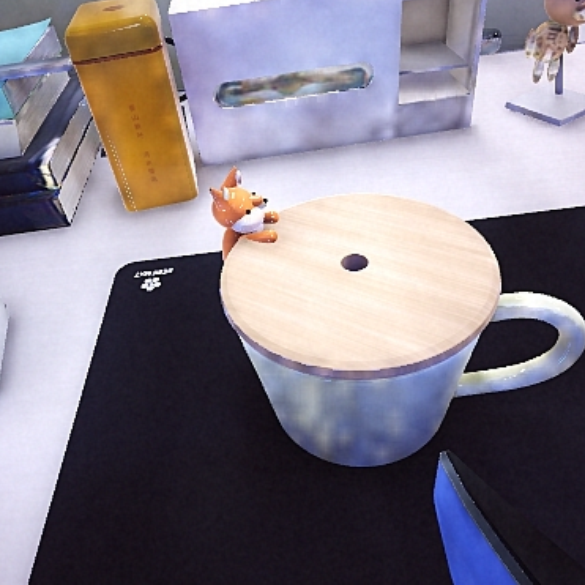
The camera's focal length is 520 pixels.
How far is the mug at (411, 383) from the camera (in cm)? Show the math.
True size ≈ 11.7 cm
Edges: (272, 405), (578, 358)
Apparent size = √((578 - 272)² + (405 - 358)²) = 310 px
Depth = focal length · true size / apparent size = 520 · 11.7 / 310 = 19.6 cm
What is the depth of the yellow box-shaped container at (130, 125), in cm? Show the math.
True size ≈ 11.0 cm
Edges: (119, 53), (163, 205)
Apparent size = √((163 - 119)² + (205 - 53)²) = 158 px
Depth = focal length · true size / apparent size = 520 · 11.0 / 158 = 36.2 cm
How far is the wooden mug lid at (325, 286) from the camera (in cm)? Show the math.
True size ≈ 9.9 cm
Edges: (220, 286), (501, 286)
Apparent size = 501 - 220 = 281 px
Depth = focal length · true size / apparent size = 520 · 9.9 / 281 = 18.3 cm
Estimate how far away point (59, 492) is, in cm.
22.4
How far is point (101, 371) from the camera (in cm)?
27.4
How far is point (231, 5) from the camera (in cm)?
36.6
